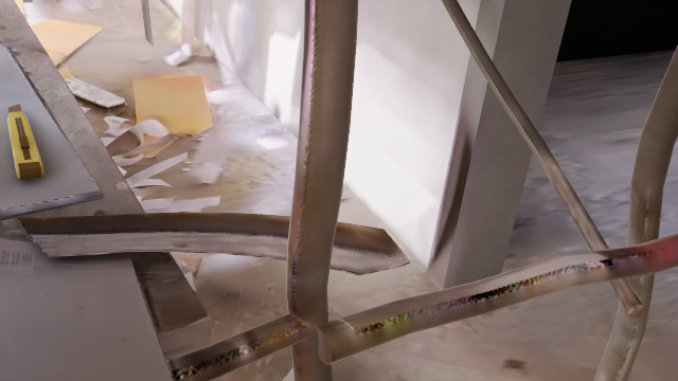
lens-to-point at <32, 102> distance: 100.5 cm
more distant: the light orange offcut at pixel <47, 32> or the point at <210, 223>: the light orange offcut at pixel <47, 32>
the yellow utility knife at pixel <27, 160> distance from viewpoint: 85.6 cm
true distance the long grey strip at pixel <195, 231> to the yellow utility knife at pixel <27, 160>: 23.2 cm
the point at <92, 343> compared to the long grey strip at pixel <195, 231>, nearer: the point at <92, 343>
